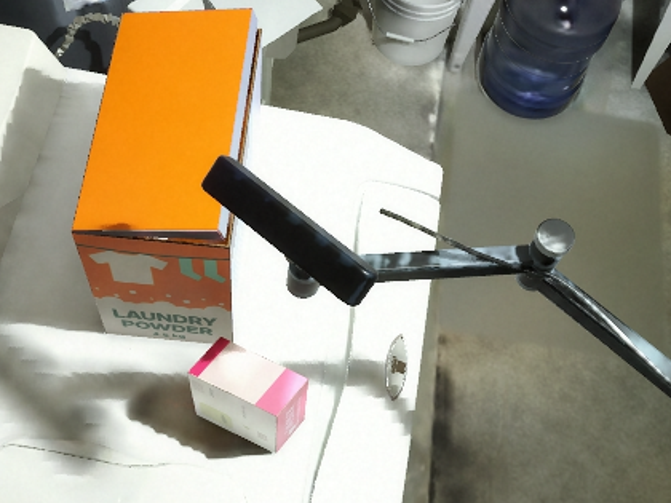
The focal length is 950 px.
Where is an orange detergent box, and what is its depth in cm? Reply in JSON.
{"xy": [123, 219], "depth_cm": 93.8}
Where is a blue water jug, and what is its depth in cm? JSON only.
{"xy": [545, 39], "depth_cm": 223.4}
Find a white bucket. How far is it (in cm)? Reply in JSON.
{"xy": [412, 21], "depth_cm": 239.0}
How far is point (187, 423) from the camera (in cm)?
114.4
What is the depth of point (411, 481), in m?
2.070
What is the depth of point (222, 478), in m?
1.118
